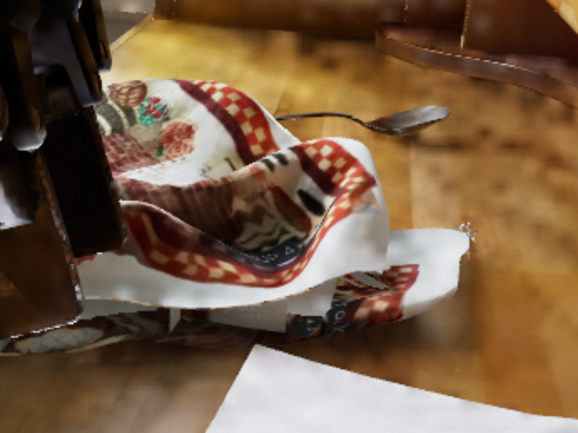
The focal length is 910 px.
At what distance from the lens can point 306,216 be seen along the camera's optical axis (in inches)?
19.50

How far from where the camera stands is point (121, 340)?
1.333 feet

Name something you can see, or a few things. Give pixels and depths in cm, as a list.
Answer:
- metal spoon [400,127]: 72.5 cm

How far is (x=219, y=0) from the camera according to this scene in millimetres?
1033

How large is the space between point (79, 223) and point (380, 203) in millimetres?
258

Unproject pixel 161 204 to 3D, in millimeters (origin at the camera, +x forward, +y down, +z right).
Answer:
(469, -6, -65)

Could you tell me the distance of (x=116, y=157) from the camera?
54.9 cm

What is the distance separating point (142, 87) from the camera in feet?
1.95

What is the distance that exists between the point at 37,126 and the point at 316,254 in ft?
0.89

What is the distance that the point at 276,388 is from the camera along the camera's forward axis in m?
0.39

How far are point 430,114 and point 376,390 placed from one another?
1.221 ft

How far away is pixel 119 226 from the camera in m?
0.24

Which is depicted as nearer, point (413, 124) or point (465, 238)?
point (465, 238)

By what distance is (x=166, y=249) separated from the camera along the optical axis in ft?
1.41

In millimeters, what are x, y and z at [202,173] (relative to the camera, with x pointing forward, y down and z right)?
(534, -26, -50)

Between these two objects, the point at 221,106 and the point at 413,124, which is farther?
the point at 413,124

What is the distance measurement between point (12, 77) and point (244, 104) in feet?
1.23
